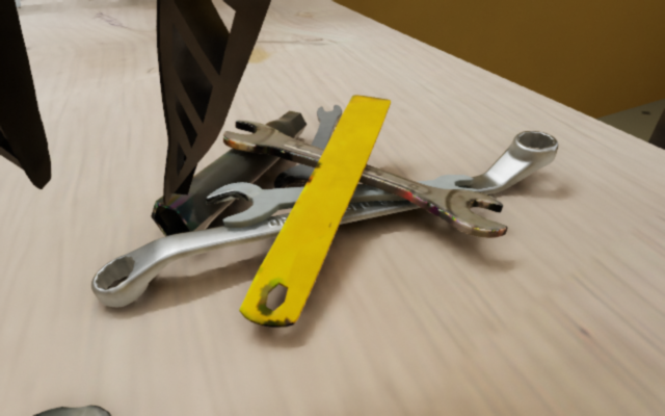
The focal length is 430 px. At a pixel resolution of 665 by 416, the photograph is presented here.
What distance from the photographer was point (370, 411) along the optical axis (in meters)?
0.143

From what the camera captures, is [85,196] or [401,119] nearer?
[85,196]

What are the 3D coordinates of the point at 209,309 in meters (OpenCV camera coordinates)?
(-0.050, 0.041, 0.178)

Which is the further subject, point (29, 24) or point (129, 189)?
point (29, 24)

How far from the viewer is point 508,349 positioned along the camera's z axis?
0.161 meters

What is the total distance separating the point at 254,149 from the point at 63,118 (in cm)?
18.6

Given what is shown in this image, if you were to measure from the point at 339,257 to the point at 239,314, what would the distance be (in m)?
0.052

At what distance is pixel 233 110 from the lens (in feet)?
1.083

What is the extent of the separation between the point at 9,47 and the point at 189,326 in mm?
110

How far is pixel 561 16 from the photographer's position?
1.517 meters

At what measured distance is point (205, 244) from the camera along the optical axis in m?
0.183

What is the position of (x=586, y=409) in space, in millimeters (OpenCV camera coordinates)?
(84, 66, 143)

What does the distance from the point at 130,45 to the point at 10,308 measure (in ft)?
1.203

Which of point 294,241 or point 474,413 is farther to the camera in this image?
point 294,241

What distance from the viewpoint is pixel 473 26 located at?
4.500ft

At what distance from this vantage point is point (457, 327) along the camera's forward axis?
0.169 metres

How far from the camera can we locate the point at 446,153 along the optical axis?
0.276 meters
